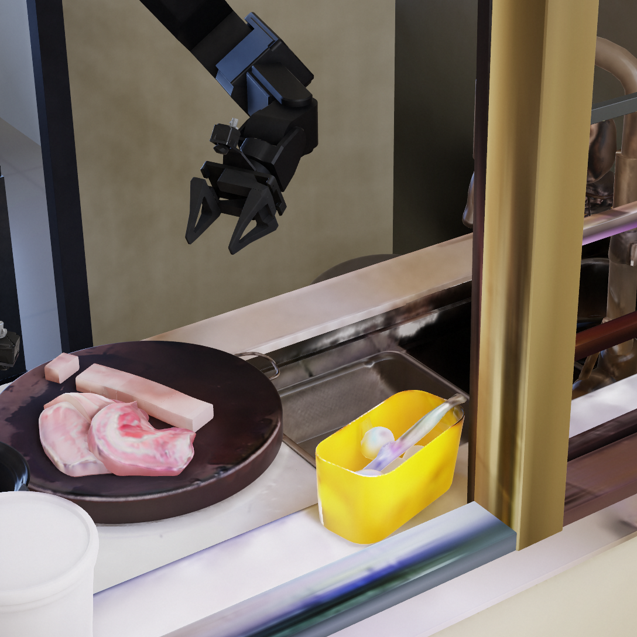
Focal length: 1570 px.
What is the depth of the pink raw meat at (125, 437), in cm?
170.5
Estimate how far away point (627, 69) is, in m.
1.63
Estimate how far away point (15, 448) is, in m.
1.71
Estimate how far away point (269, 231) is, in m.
1.95
